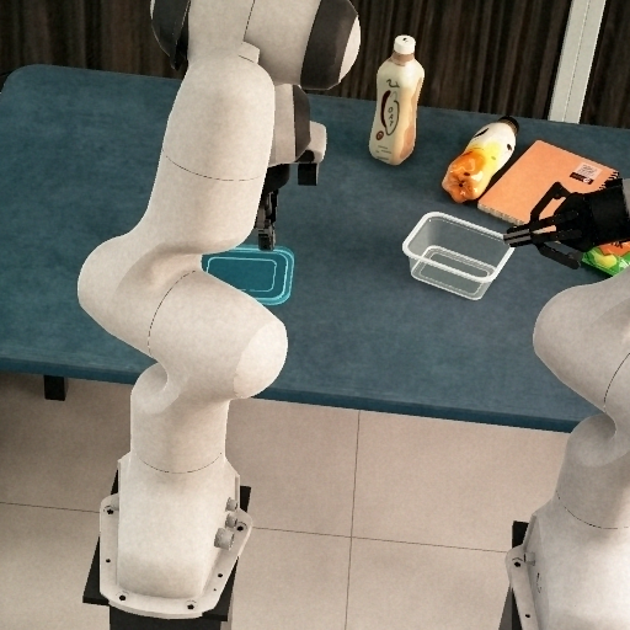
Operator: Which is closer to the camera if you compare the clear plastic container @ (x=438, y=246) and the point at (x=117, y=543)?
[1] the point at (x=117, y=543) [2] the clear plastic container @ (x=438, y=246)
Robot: 1
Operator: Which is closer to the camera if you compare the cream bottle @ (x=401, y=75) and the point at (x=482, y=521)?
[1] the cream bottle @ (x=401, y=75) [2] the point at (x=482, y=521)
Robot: 1
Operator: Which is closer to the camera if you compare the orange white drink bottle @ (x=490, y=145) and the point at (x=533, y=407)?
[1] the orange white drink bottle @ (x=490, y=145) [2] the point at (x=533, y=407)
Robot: 2
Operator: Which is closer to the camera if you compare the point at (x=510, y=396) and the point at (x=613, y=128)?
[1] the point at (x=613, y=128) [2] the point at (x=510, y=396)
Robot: 2
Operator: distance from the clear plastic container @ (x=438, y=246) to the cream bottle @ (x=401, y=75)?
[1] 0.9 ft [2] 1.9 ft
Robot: 1
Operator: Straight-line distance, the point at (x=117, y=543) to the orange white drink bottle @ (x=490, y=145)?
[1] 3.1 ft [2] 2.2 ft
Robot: 1
